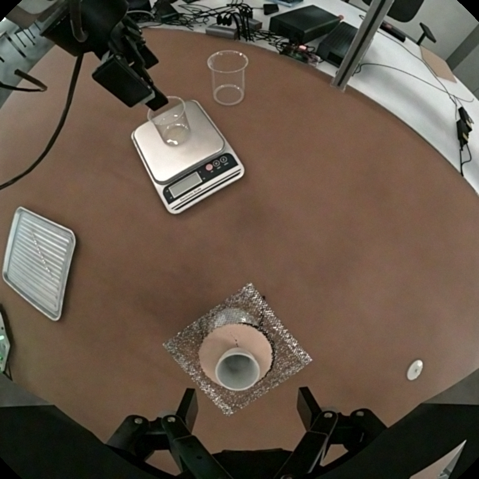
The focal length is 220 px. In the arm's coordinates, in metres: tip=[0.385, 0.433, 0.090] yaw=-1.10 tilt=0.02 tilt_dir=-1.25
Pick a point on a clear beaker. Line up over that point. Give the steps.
Clear beaker: at (170, 127)
Going straight down, the gripper lands at: (243, 359)
Gap right in the image ~ -0.104 m
Gap up in the image ~ 0.304 m
Image right, in the arm's axes = (cos(yaw), sin(yaw)) = (cos(-1.10), sin(-1.10)) = (0.454, -0.891)
Image up, in the arm's axes = (-sin(yaw), cos(yaw)) = (0.891, 0.454)
Move = gap right * image right + gap up * image up = -0.104 * (0.454, -0.891) + 0.304 * (0.891, 0.454) = (0.224, 0.231) m
Target = tip + move = (0.385, 0.433) + (0.224, 0.231) = (0.609, 0.664) m
Distance to move = sqrt(0.224**2 + 0.231**2) = 0.322 m
Lined up to begin with (within 0.02 m)? 0.322 >= 0.02, so no
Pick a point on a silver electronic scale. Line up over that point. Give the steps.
Silver electronic scale: at (180, 177)
Going straight down, the gripper lands at: (243, 359)
Gap right in the image ~ -0.101 m
Gap up in the image ~ 0.250 m
Image right, in the arm's axes = (cos(yaw), sin(yaw)) = (cos(-1.10), sin(-1.10)) = (0.454, -0.891)
Image up, in the arm's axes = (-sin(yaw), cos(yaw)) = (0.891, 0.454)
Move = gap right * image right + gap up * image up = -0.101 * (0.454, -0.891) + 0.250 * (0.891, 0.454) = (0.177, 0.203) m
Target = tip + move = (0.385, 0.433) + (0.177, 0.203) = (0.562, 0.636) m
Distance to move = sqrt(0.177**2 + 0.203**2) = 0.269 m
Lined up to begin with (within 0.02 m)? 0.269 >= 0.02, so no
